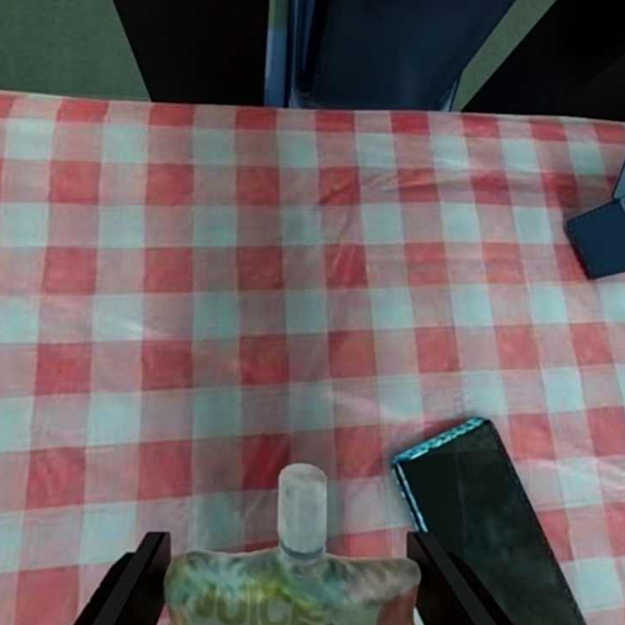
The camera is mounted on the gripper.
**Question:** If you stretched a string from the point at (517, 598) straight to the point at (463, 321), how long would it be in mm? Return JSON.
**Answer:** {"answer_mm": 167}

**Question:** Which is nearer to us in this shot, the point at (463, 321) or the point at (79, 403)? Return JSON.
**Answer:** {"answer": "point at (79, 403)"}

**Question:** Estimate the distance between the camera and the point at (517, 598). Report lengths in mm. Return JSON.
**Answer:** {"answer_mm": 183}

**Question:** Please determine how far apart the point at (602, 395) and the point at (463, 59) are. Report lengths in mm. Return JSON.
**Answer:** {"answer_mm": 384}

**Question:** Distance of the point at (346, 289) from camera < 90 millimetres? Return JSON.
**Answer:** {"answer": false}

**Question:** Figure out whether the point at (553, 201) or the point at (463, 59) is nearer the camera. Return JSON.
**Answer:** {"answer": "point at (553, 201)"}

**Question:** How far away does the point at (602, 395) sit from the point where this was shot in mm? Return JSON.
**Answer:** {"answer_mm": 234}

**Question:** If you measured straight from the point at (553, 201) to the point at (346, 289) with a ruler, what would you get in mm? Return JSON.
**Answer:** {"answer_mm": 189}

